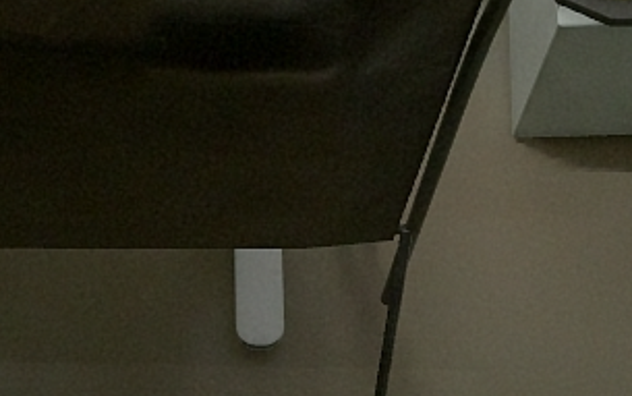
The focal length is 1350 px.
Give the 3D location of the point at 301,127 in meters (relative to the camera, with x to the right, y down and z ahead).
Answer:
(-0.015, -0.072, 1.386)

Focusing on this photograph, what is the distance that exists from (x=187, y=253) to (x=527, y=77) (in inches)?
23.47

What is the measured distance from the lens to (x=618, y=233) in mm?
2153

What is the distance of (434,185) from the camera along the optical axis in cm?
160.3

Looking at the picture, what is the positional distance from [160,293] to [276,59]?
881mm

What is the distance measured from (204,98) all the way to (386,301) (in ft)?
2.159

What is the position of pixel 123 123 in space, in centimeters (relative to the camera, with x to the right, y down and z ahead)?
(-19.6, -7.6, 137.1)

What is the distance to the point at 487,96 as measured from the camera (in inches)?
88.75

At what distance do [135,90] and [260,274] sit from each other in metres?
0.769

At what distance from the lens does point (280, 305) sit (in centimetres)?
201.3

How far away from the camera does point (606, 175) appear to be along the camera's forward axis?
7.220 ft

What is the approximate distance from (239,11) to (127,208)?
1.502 feet

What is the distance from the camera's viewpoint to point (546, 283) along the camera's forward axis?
6.898 ft

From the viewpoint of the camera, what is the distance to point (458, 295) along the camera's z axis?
208.1cm

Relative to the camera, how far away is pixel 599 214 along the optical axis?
2166 mm

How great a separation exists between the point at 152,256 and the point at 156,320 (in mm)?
107

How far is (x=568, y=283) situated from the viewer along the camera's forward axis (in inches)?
82.89

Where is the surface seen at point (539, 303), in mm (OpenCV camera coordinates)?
(342, 162, 2085)
